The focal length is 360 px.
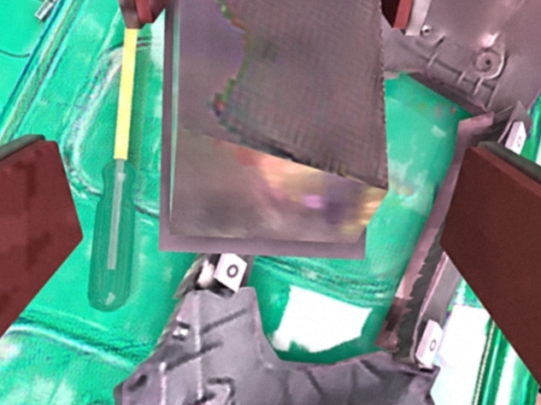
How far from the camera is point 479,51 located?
21.7cm

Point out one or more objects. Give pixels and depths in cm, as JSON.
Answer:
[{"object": "dark grey box", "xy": [302, 132], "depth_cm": 6.2}]

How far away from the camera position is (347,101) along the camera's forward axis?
0.217 ft

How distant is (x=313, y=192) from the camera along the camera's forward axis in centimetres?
7.0

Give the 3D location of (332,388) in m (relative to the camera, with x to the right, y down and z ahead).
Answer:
(0.032, 0.097, 0.186)

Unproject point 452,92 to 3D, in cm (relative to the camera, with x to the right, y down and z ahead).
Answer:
(11.3, -6.7, 21.7)

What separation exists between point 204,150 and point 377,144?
1.26 inches

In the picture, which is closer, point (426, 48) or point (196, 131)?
point (196, 131)

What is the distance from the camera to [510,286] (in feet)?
0.183

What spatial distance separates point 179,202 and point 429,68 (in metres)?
0.199

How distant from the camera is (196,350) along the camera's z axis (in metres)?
0.168

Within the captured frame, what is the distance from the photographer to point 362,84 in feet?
0.224

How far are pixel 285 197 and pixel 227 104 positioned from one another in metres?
0.024

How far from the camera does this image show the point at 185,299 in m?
0.169

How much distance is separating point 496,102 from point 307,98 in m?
0.207

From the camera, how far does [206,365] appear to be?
0.169 meters
